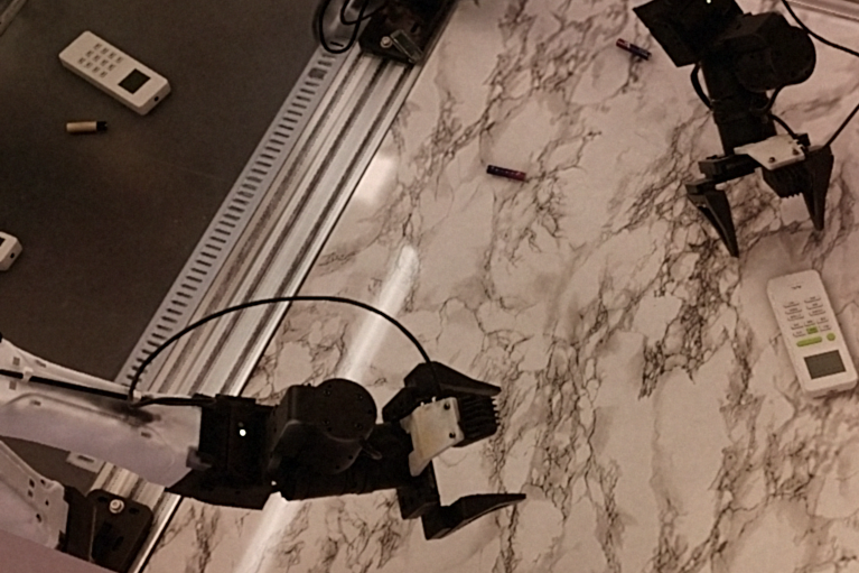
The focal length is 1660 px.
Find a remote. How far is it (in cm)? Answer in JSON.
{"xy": [131, 77], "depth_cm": 188.9}
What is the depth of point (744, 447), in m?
1.623
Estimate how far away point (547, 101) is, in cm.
186.4
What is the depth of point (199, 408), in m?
1.319
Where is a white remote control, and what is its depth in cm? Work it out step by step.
Location: (797, 294)
Opposite edges: (785, 342), (837, 324)
Apparent size = √((837 - 785)² + (342 - 324)²) = 55 px
Actual size ≈ 5.7 cm
Depth = focal length · actual size / apparent size = 1660 · 5.7 / 55 = 172.0 cm
